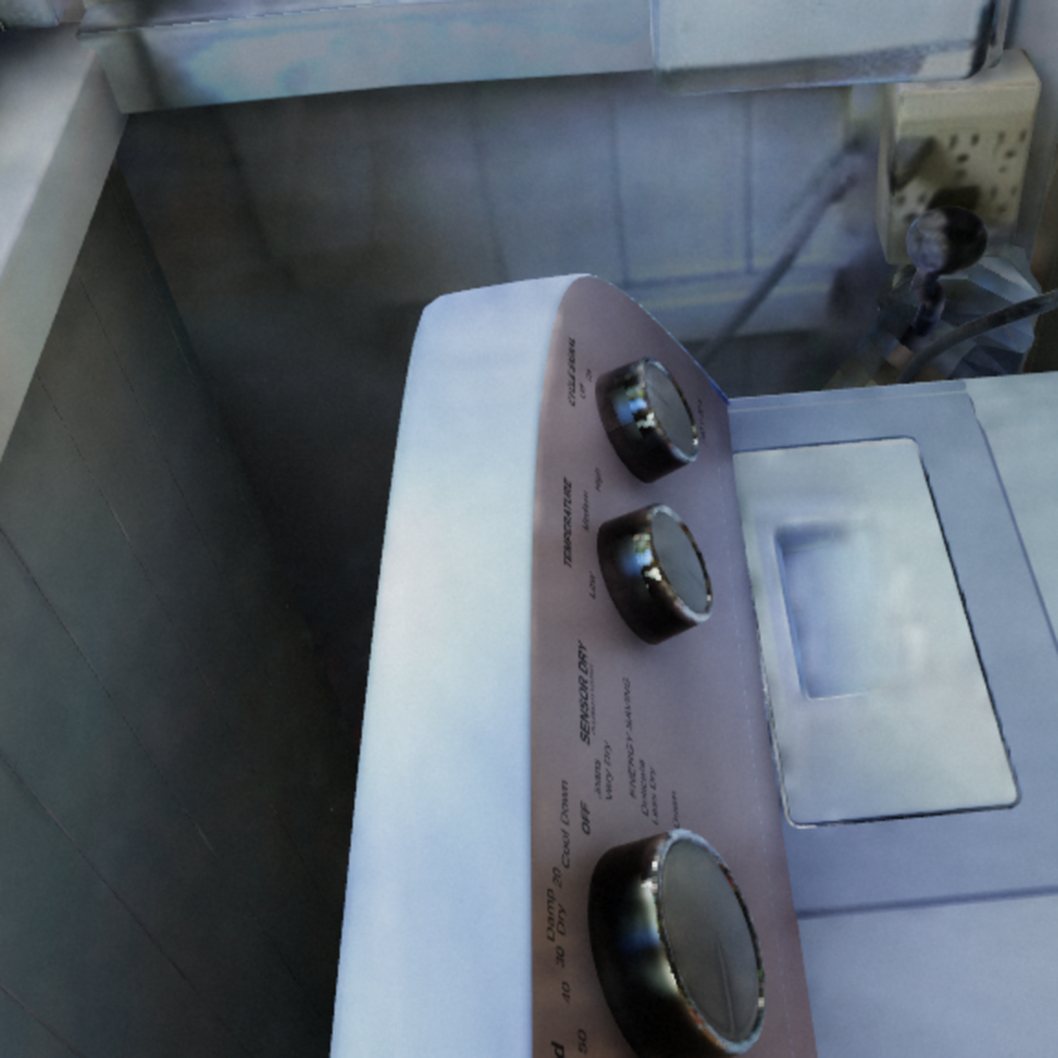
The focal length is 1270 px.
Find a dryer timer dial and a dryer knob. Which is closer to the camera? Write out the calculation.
Dryer timer dial: pixel (669, 948), depth: about 35.6 cm
Dryer knob: pixel (654, 450), depth: about 53.1 cm
Compare the depths: 35.6 < 53.1
Answer: dryer timer dial
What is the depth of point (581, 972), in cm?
35.4
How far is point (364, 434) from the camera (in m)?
0.903
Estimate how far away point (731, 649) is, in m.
0.563
